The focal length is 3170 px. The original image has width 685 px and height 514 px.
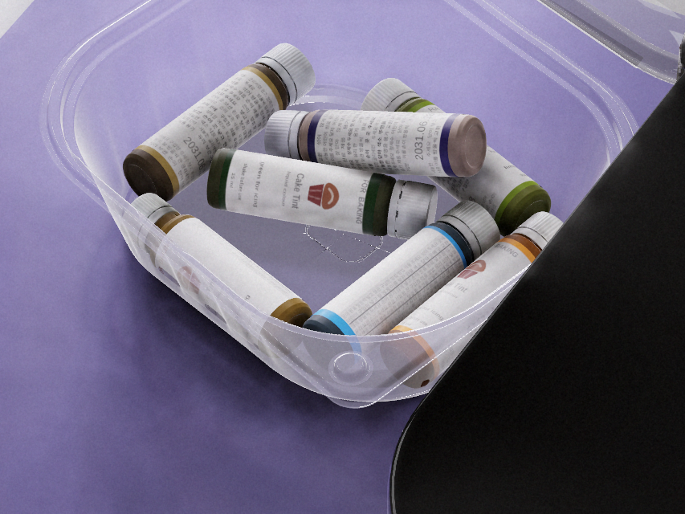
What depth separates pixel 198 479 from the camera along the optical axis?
3.462ft

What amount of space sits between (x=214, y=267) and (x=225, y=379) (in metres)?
0.04

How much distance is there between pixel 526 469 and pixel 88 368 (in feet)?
1.37

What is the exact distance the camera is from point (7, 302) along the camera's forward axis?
1.11 meters

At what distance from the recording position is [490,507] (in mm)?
683

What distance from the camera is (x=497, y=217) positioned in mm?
1105

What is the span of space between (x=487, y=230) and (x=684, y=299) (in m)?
0.38

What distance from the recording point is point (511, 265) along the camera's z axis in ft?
3.55

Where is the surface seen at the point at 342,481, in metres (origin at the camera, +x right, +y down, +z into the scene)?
(0.000, 0.075, 1.054)

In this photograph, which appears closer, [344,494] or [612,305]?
[612,305]

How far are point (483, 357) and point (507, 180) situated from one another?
0.40 metres

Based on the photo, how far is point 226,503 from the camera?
3.441ft

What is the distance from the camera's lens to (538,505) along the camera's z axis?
68.3 centimetres

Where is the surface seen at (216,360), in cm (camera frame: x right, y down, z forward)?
(-4.3, 3.5, 108.9)

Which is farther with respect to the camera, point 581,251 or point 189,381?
point 189,381

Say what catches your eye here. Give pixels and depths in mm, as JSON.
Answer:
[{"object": "white bottle", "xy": [242, 104], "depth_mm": 1136}]

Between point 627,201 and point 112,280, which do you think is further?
point 112,280

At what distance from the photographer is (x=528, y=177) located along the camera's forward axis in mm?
1110
